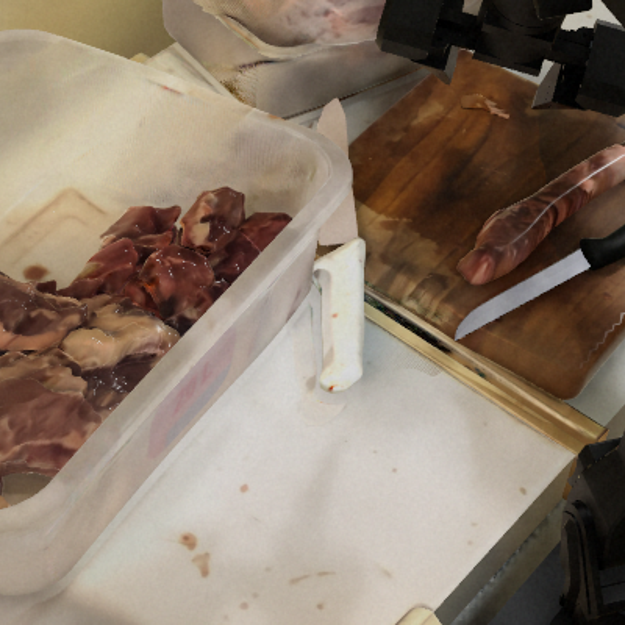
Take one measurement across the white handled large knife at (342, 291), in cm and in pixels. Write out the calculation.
True size ≈ 3.9 cm
Opposite edges: (318, 291), (363, 291)
Size in pixels = 363 - 318 = 45 px
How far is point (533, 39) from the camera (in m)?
0.951
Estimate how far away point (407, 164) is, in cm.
127.9
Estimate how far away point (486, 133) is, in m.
1.315
